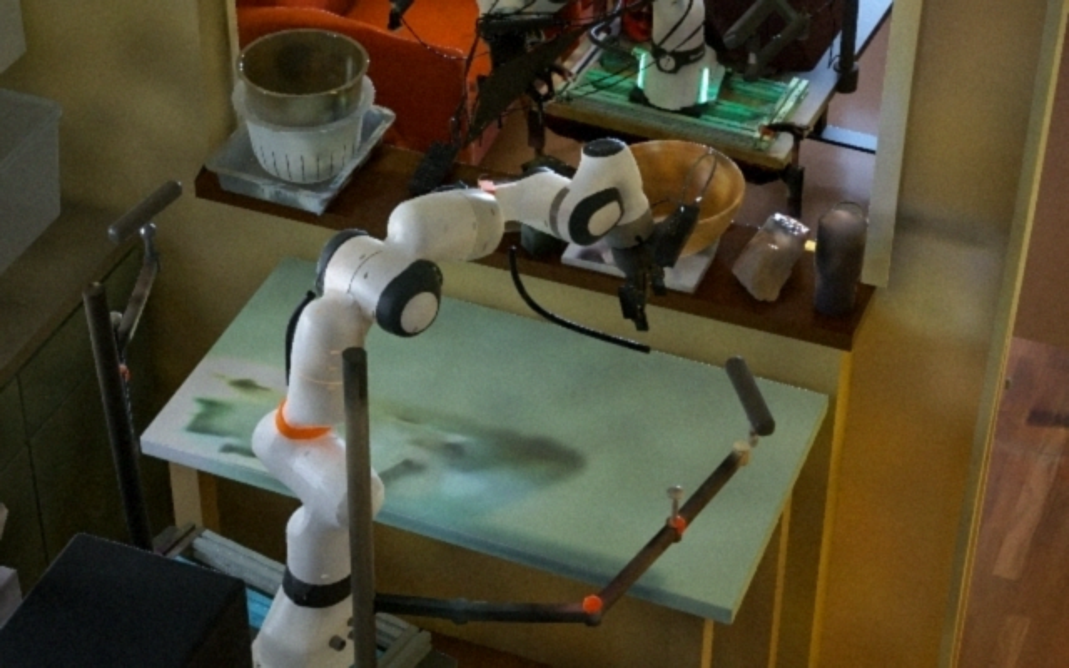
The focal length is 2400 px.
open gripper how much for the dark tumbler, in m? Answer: The dark tumbler measures 0.09 m across.
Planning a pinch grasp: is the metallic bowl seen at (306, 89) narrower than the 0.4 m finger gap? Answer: yes
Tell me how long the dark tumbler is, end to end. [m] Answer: The longest measurement of the dark tumbler is around 0.19 m.
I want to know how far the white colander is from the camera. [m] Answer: In camera coordinates, the white colander has a depth of 4.40 m.
